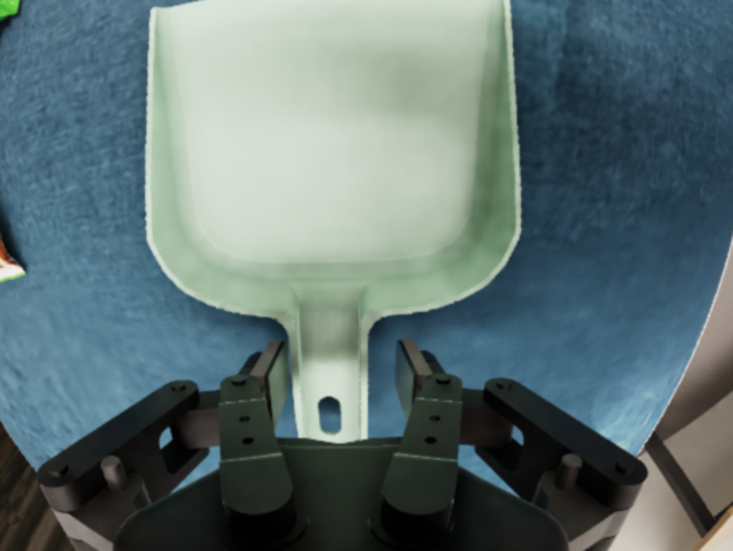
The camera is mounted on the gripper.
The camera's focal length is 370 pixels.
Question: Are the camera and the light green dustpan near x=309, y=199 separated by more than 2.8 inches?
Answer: Yep.

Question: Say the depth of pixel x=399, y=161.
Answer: Approx. 5.6 inches.

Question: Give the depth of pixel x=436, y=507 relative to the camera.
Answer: Approx. 1.9 inches.

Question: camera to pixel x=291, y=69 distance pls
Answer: Approx. 4.9 inches.

